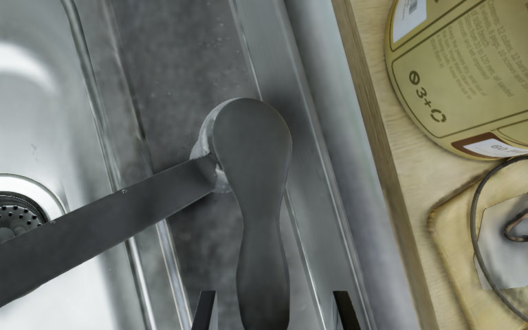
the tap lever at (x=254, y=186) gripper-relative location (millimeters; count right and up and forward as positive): [-9, +49, +20]
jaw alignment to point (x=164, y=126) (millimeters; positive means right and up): [-76, +56]
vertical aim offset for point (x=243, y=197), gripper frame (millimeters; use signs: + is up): +45
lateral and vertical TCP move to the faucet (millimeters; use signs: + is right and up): [-95, +22]
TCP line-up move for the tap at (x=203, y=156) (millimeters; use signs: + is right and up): [-37, +55]
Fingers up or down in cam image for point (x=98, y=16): up
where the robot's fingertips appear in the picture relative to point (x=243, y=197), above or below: below
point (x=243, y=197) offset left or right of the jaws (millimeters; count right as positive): -14
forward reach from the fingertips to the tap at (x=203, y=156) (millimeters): 51
